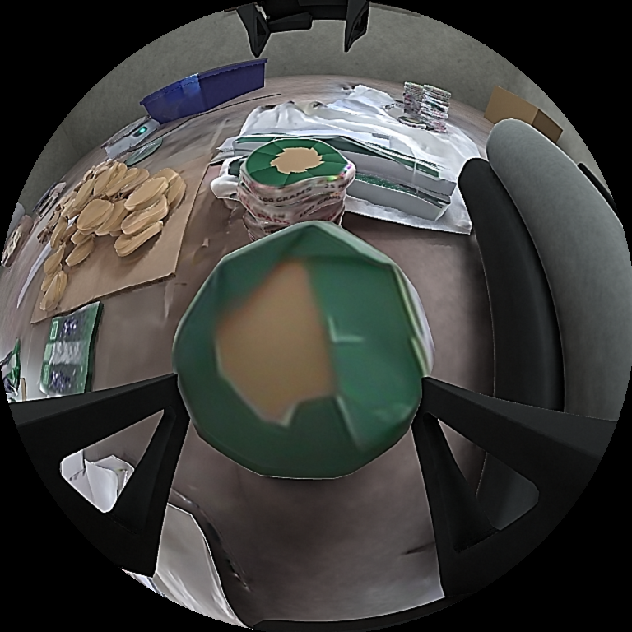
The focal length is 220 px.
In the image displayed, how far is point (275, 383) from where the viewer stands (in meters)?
0.066

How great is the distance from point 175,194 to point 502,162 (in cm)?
46.3

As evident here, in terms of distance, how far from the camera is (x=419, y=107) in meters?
0.518

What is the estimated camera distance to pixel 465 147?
1.403 ft

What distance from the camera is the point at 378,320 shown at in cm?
7.4

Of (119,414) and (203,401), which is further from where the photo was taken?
(203,401)

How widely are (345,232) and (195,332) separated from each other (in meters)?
0.072

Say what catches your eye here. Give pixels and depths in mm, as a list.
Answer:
- round green packet (340,338): 72 mm

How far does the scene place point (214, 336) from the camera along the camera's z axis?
0.071 meters

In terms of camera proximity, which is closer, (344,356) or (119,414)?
(119,414)

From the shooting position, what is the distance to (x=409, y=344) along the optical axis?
0.228 feet

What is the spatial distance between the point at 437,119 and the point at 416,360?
2.779 ft

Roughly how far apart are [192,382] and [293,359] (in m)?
0.036

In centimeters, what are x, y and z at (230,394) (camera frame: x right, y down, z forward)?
(-2.7, 2.5, 6.3)

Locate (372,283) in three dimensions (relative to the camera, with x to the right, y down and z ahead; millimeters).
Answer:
(21, -12, 79)

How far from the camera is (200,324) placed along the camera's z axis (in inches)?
2.84

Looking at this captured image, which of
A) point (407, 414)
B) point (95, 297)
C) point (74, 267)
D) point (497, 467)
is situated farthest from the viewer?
point (74, 267)

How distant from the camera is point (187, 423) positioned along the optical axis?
6.6 cm
